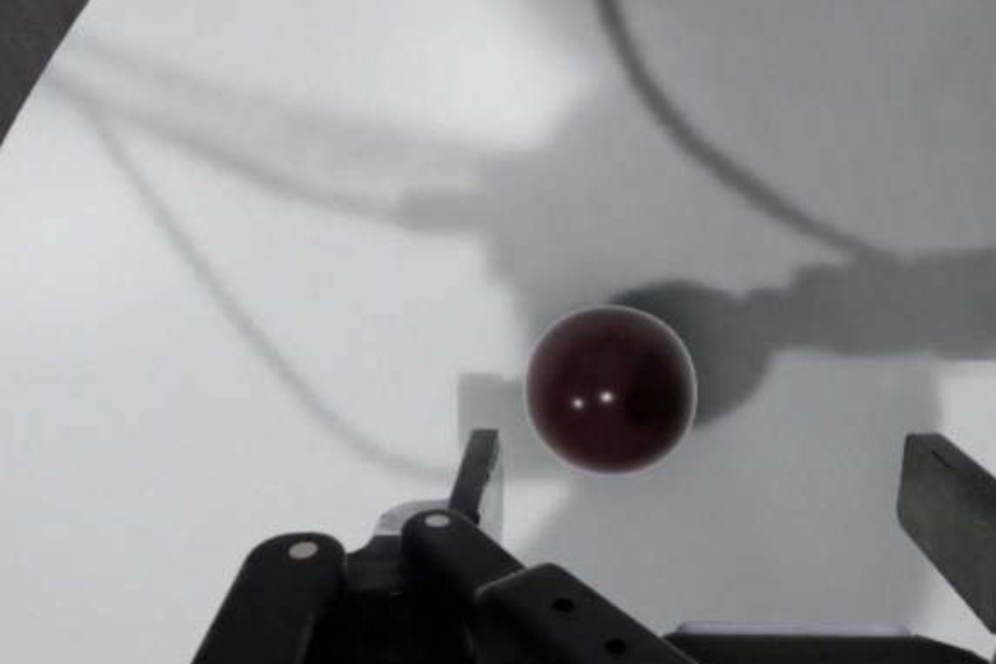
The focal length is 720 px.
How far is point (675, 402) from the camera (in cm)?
20.2
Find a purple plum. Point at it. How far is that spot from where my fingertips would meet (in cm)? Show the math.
Where the fingertips would meet: pixel (690, 445), depth ≈ 16.7 cm
Purple plum: pixel (635, 418), depth ≈ 19.7 cm
Ahead = object depth - fingertip depth = 19.7 - 16.7 = 3.0 cm
Right of the fingertips ≈ -0.9 cm
Down from the fingertips ≈ -0.1 cm
Total distance = sqrt(ahead^2 + right^2 + down^2) = sqrt(3.0^2 + (-0.9)^2 + (-0.1)^2) = 3.1 cm
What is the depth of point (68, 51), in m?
0.229
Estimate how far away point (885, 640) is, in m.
0.089
